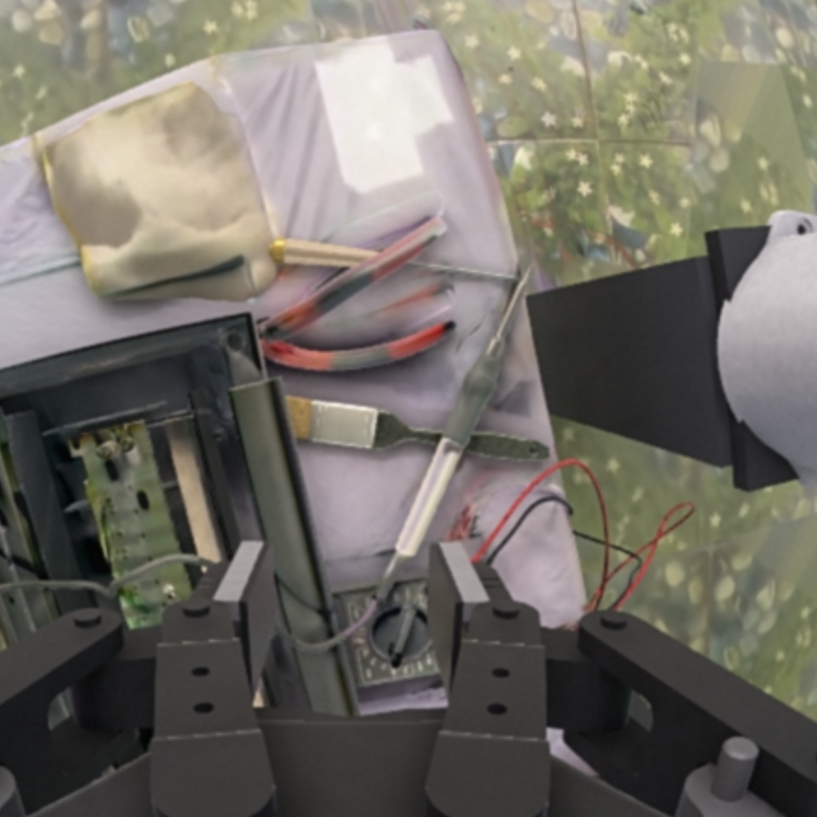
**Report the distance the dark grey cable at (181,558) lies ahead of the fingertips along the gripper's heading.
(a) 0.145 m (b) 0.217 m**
(a) 0.145 m

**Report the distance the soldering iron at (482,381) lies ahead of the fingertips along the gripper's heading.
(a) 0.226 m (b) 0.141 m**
(a) 0.226 m

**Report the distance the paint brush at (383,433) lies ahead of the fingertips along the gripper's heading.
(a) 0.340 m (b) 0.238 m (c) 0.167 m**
(b) 0.238 m

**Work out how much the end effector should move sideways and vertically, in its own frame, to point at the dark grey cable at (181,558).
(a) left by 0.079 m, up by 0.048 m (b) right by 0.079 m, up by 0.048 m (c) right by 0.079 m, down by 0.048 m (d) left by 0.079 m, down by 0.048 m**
(d) left by 0.079 m, down by 0.048 m

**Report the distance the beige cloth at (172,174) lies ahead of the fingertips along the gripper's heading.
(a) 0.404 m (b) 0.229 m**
(b) 0.229 m

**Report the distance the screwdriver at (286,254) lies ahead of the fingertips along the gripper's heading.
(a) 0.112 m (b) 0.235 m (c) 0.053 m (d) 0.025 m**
(b) 0.235 m

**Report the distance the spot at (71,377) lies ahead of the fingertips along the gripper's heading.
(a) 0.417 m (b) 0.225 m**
(b) 0.225 m

